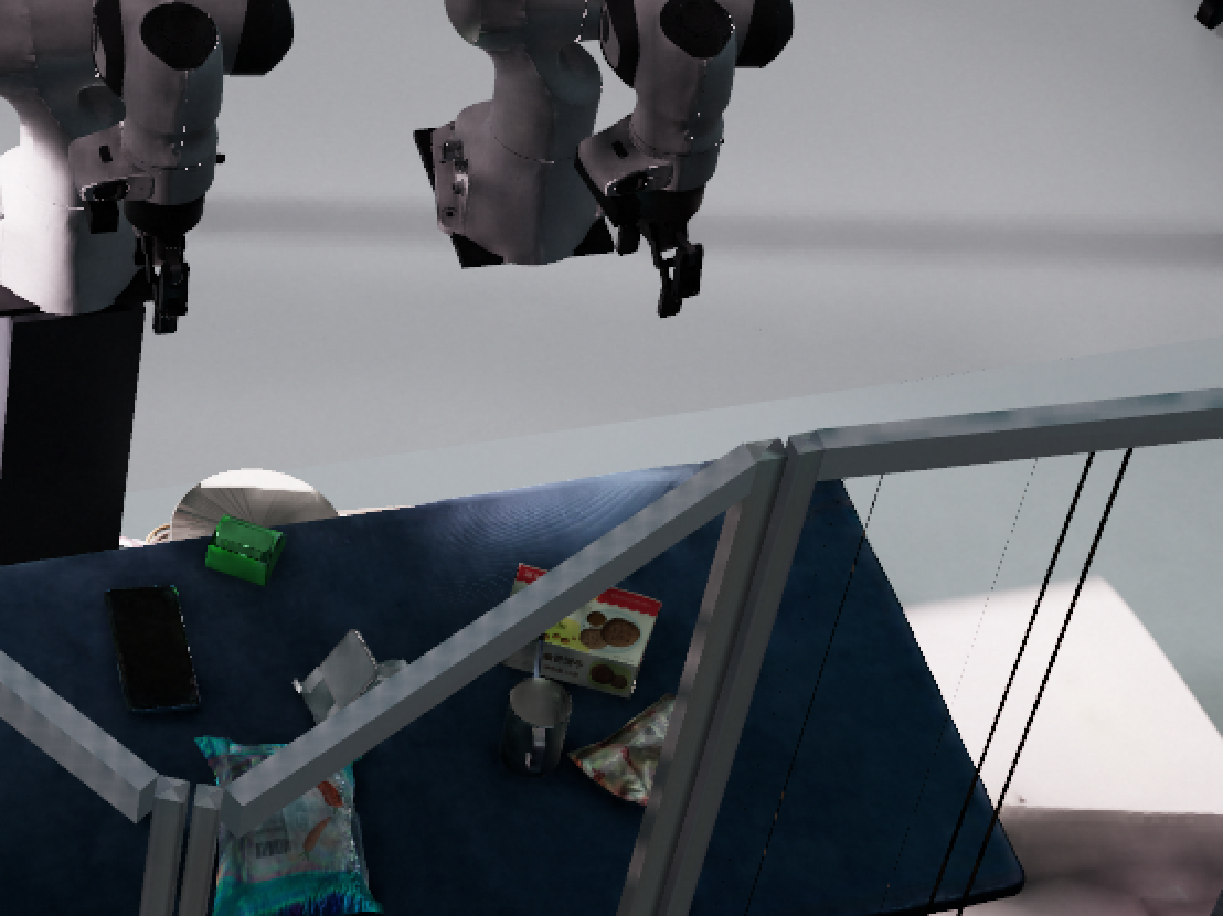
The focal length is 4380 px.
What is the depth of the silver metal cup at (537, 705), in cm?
444.8
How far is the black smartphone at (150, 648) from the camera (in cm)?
455.8
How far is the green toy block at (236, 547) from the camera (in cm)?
450.5
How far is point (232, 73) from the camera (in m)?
4.006
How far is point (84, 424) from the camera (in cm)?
463.9
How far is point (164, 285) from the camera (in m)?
4.017
